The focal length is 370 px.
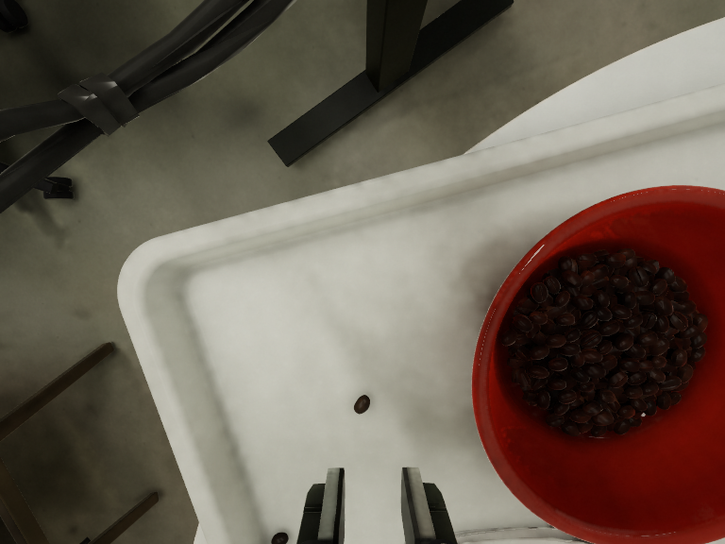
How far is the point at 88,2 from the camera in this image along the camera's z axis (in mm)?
864

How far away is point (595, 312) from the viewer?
0.634ft

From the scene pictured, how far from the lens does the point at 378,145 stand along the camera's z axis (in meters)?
0.904

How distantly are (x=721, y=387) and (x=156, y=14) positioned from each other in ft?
3.797

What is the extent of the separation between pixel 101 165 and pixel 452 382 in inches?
40.81

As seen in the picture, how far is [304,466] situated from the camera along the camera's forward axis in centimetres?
22.4

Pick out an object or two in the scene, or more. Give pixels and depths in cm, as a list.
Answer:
- chair [63,379]: 79.8 cm
- beans [636,380]: 19.6 cm

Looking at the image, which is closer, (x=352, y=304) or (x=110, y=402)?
(x=352, y=304)

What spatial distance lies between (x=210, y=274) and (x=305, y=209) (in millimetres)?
72

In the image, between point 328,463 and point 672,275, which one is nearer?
point 672,275

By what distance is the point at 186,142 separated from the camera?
0.905m

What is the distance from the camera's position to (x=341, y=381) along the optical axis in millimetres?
217

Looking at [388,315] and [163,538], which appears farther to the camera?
[163,538]

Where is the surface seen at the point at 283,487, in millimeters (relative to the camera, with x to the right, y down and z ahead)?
(-48, 131, 226)

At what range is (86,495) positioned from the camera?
40.62 inches

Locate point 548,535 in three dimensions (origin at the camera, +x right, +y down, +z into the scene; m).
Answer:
(0.113, 0.160, 0.225)

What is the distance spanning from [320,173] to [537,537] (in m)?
0.826

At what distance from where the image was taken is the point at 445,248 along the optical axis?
0.206 metres
